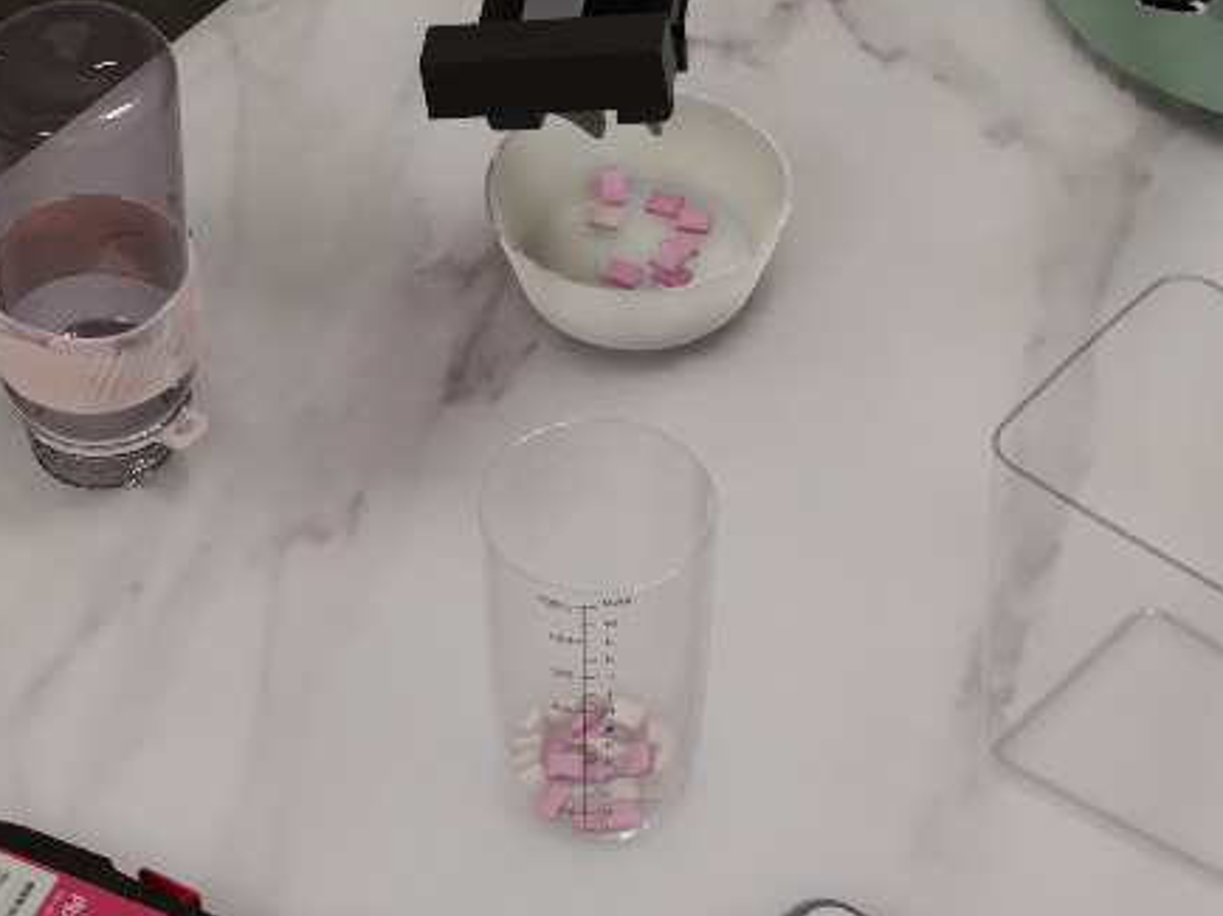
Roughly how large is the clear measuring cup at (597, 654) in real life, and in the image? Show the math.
Real size ≈ 16.5 cm
Edge pixels: (597, 417), (597, 844)
Size in pixels = 844 − 417 = 427 px
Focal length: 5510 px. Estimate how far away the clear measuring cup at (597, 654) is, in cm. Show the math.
Distance from the camera = focal length × real size / size in pixels = 5510 × 16.5 / 427 = 212.9 cm
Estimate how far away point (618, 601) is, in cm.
192.6
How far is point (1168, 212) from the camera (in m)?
2.254
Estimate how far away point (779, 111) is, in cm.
230.7
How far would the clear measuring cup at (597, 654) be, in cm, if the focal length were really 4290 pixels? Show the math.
Distance from the camera = focal length × real size / size in pixels = 4290 × 16.5 / 427 = 165.8 cm
